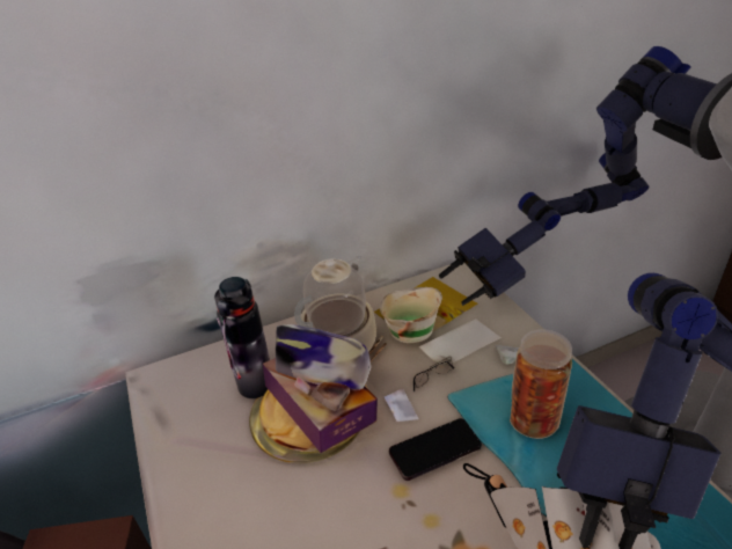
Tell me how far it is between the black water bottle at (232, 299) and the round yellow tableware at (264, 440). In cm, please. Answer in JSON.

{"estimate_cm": 29.6}

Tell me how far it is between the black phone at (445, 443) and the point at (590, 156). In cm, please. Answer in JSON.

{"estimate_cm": 98.9}

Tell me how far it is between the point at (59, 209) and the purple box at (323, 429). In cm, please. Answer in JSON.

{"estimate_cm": 66.0}

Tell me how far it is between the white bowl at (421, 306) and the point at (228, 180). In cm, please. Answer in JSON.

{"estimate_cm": 55.0}

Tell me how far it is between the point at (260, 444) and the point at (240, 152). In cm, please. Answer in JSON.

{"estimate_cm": 59.9}

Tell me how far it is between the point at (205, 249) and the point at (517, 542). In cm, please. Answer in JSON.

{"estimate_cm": 86.5}

